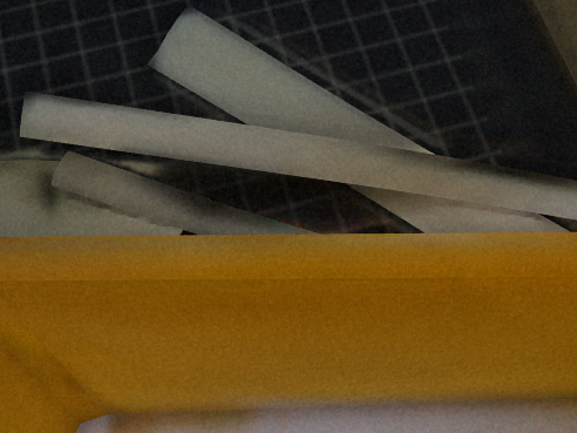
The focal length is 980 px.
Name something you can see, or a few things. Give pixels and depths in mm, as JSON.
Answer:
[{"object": "long paper strip", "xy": [402, 173], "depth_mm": 225}, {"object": "thin paper strip", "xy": [225, 222], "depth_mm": 225}]

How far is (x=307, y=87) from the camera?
0.790 ft

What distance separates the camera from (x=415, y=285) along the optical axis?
0.161 metres

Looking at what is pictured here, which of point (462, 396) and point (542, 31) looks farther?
point (542, 31)

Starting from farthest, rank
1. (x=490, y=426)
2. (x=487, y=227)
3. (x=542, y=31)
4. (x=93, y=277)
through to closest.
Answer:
(x=542, y=31) → (x=487, y=227) → (x=490, y=426) → (x=93, y=277)

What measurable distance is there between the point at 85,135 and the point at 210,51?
1.61 inches

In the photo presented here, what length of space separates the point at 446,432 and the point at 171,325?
57mm

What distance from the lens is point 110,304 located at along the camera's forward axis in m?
0.167

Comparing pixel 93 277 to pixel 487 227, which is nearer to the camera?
pixel 93 277

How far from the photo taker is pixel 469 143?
23.8cm

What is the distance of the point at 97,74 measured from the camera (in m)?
0.252

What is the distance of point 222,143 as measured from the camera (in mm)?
228

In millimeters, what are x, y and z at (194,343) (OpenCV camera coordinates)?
(-17, 22, 174)

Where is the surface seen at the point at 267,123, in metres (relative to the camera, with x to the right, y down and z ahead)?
(-0.005, -0.023, 0.241)

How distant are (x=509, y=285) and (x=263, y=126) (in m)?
0.097

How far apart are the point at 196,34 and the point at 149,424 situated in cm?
10.6

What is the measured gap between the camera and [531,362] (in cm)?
17.8

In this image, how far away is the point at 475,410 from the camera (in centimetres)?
18.8
